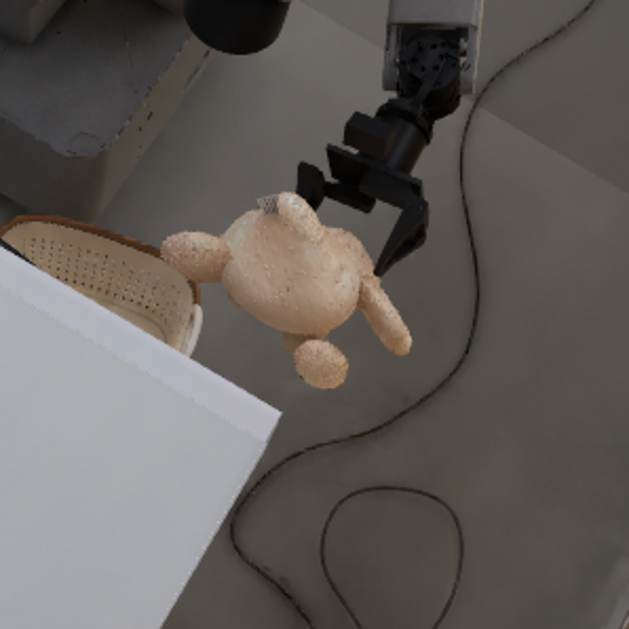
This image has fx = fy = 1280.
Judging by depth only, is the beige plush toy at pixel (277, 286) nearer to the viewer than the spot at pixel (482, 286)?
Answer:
Yep
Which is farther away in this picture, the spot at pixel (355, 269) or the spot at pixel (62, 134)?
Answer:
The spot at pixel (62, 134)
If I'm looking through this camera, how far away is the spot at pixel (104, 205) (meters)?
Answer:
1.81 meters
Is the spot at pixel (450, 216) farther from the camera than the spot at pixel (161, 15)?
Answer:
Yep
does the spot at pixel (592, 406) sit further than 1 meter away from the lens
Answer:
Yep
